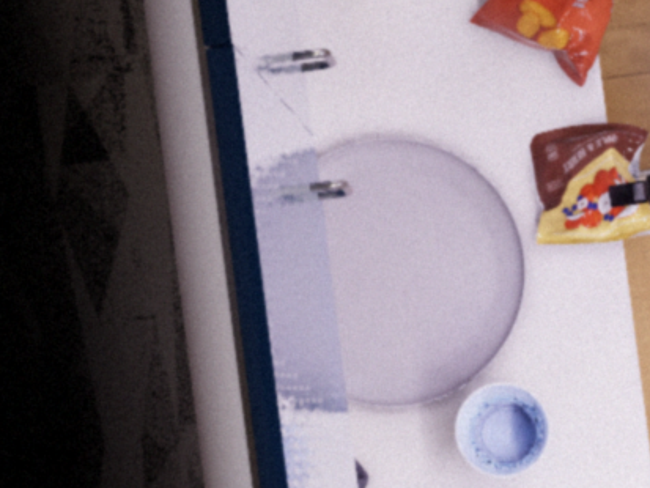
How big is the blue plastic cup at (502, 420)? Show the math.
Real size ≈ 9.2 cm
Edge pixels: (502, 382), (502, 478)
Size in the image = 478 − 382 = 96 px
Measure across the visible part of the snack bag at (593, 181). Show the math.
Real size ≈ 12.1 cm
Edge pixels: (588, 124), (599, 242)
Size in the image = √((599 − 588)² + (242 − 124)²) = 119 px
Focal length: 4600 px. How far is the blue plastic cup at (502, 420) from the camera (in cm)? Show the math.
Distance from the camera = focal length × real size / size in the image = 4600 × 9.2 / 96 = 440.8 cm
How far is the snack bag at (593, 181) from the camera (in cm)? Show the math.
Distance from the camera = focal length × real size / size in the image = 4600 × 12.1 / 119 = 467.7 cm
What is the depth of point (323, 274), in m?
3.84
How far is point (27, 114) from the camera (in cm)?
277.2
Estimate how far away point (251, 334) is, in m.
3.13
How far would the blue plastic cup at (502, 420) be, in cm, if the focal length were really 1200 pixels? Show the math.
Distance from the camera = focal length × real size / size in the image = 1200 × 9.2 / 96 = 115.0 cm
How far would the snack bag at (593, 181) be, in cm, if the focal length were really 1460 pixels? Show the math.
Distance from the camera = focal length × real size / size in the image = 1460 × 12.1 / 119 = 148.5 cm
